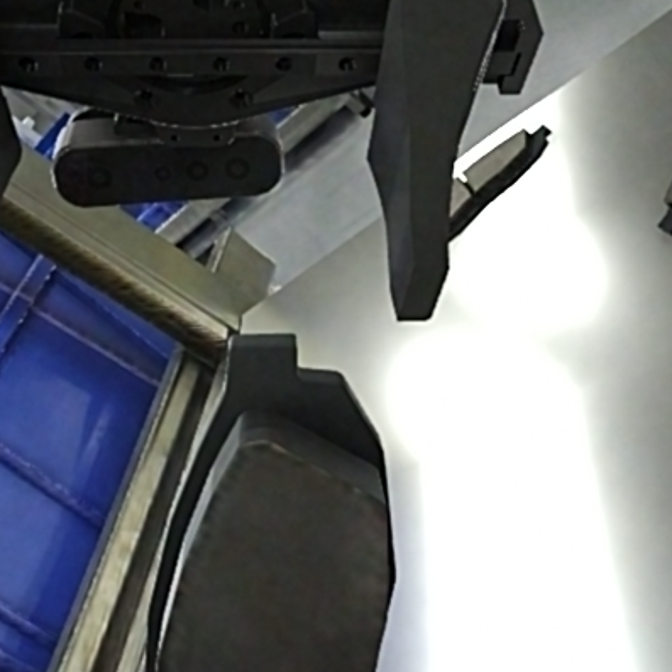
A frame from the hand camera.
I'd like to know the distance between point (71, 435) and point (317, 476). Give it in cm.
62.2 centimeters
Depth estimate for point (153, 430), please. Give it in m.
0.640 meters
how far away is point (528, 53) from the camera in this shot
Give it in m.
0.197 meters
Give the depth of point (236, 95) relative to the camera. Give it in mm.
218 millimeters
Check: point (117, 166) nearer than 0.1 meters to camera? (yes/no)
no
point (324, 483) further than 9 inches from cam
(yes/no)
no
